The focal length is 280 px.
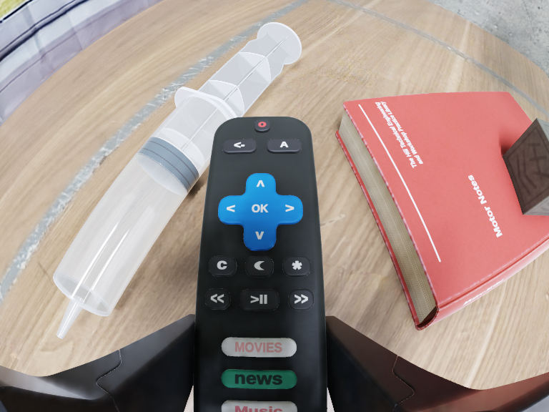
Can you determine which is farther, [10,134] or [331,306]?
[10,134]

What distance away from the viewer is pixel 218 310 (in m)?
0.078

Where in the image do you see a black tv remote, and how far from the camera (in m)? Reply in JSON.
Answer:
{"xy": [240, 348], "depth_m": 0.072}

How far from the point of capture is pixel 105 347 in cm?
15.2

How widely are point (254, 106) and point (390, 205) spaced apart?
151 mm

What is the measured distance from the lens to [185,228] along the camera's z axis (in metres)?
0.193

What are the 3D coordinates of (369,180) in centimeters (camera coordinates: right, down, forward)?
(7.0, -1.9, 19.6)

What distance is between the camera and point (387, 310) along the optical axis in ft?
0.545

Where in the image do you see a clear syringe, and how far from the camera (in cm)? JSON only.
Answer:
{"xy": [160, 179], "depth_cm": 16.0}

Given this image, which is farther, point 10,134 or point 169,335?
point 10,134

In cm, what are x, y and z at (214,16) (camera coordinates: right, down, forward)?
(-9.0, -28.2, 34.1)

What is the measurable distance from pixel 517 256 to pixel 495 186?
57 millimetres

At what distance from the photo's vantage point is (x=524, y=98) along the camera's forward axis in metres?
0.282

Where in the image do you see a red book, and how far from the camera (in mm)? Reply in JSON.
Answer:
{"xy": [440, 252], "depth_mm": 145}

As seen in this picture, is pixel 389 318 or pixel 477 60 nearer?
pixel 389 318

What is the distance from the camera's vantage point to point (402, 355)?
5.96 inches

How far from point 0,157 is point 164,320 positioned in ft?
1.079

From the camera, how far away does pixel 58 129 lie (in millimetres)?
246

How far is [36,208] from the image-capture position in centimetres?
20.1

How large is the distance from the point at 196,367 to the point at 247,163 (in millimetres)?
72
